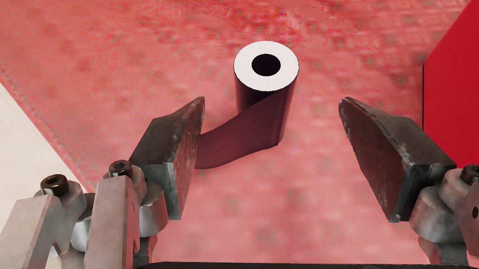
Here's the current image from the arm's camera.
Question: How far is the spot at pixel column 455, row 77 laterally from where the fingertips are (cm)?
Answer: Right: 9.7 centimetres.

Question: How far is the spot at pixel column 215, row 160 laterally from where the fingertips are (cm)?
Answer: Left: 2.7 centimetres.

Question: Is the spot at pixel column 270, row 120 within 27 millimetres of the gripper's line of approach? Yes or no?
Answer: Yes.

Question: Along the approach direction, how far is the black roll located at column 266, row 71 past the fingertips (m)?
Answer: About 0.019 metres.

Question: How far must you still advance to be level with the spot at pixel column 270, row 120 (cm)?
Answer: About 0.7 centimetres.

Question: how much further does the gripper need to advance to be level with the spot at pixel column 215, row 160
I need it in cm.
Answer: About 0.7 centimetres.

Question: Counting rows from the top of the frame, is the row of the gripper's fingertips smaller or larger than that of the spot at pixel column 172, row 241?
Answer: Smaller.

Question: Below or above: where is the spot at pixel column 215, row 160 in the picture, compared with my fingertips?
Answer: Below.

